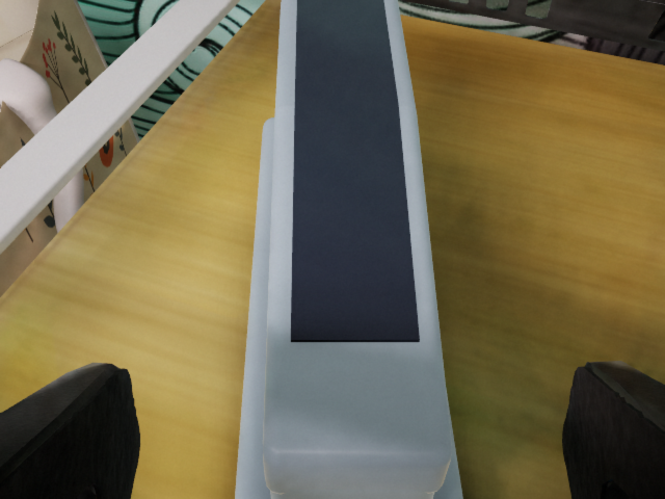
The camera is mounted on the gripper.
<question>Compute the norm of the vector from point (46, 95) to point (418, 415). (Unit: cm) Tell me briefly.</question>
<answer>About 23.8 centimeters.</answer>
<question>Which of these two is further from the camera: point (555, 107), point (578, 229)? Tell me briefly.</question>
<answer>Point (555, 107).</answer>
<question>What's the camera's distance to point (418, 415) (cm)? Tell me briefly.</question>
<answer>Estimated at 9.3 centimeters.</answer>
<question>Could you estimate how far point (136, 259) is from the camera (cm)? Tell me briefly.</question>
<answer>Estimated at 15.4 centimeters.</answer>
